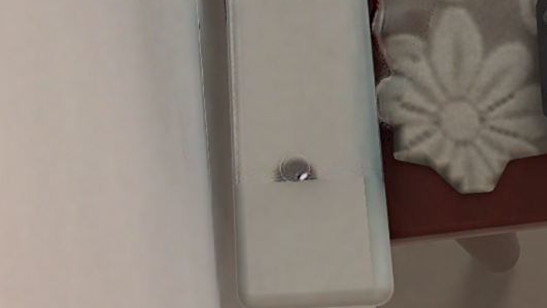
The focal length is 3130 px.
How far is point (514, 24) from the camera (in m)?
1.56
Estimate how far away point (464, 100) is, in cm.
156.2
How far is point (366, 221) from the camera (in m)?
1.53
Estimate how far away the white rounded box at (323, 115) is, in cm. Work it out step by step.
Physical size ~ 7.3 cm
Opposite edges: (231, 121), (377, 113)
Size in the image = sqrt((377 - 231)**2 + (121 - 113)**2) = 146 px
Depth = focal length * physical size / size in the image = 3130 * 7.3 / 146 = 156.5 cm
